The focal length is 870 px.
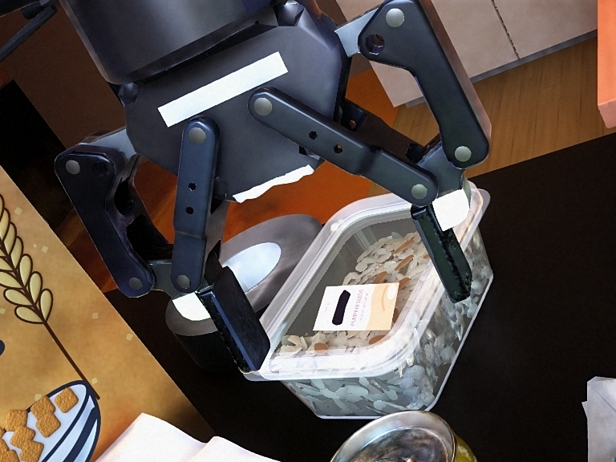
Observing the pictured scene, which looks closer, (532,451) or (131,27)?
(131,27)

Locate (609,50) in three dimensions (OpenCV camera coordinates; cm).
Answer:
(31.0, -18.5, 88.5)

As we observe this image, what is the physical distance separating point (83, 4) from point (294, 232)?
0.501 metres

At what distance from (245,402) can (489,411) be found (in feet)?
0.702

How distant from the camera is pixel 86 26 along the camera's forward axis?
0.880 feet

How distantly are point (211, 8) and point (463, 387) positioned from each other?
14.14 inches

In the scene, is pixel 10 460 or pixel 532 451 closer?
pixel 532 451

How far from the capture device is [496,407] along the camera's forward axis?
51.8cm

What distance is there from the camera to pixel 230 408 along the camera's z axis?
66.6cm

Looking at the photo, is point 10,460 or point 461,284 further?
point 10,460

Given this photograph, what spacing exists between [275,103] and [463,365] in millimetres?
334

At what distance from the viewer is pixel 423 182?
0.281 meters

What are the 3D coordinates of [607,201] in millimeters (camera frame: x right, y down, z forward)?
(219, -21, 630)

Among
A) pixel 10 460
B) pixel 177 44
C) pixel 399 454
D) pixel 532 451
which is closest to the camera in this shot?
pixel 177 44

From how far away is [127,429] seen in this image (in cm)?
53.7

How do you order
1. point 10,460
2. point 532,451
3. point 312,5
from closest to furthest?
1. point 312,5
2. point 532,451
3. point 10,460

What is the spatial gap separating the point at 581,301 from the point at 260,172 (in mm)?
330

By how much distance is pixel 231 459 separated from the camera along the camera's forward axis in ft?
1.539

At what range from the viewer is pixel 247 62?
28.1 centimetres

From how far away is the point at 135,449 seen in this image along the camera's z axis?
0.517m

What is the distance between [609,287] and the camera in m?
0.552

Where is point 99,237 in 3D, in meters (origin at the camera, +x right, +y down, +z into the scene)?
(-0.075, 0.002, 0.314)
